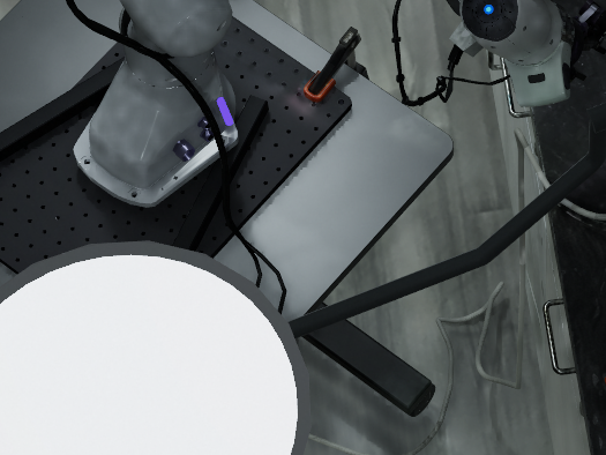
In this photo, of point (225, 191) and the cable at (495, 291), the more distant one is the cable at (495, 291).
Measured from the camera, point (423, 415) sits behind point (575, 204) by 0.8 m.
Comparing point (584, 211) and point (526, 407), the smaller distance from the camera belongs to point (584, 211).
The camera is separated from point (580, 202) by 3.8 m.
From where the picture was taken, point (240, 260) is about 3.8 m away.
